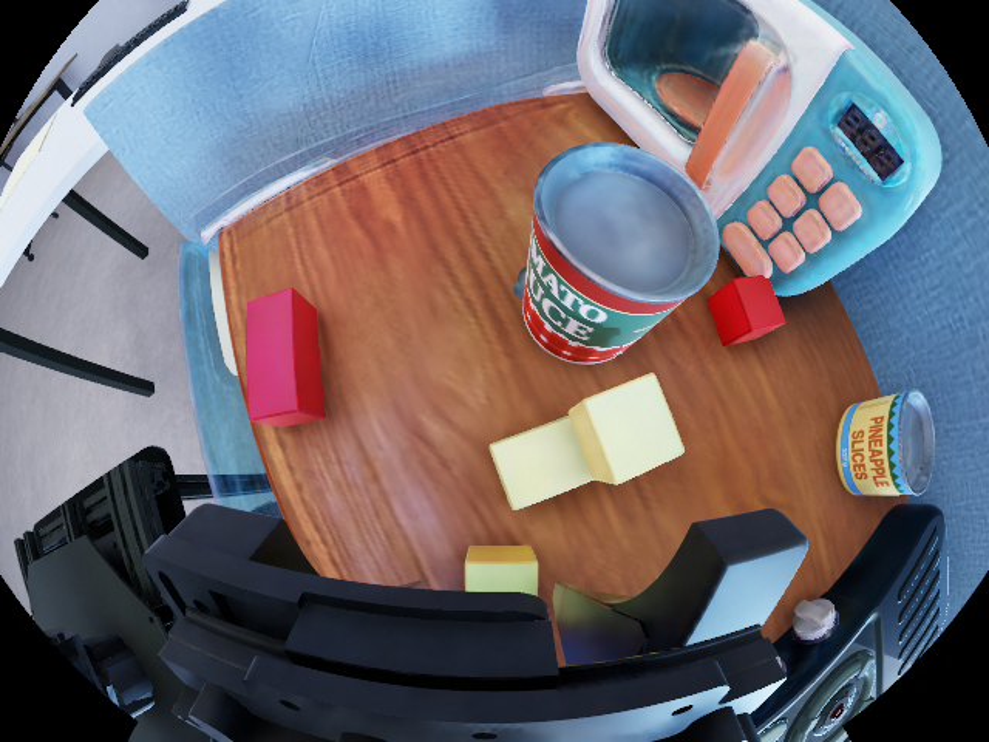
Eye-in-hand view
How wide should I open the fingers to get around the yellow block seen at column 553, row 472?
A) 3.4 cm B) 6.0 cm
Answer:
A
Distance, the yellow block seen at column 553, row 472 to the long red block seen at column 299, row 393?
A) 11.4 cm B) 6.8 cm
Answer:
A
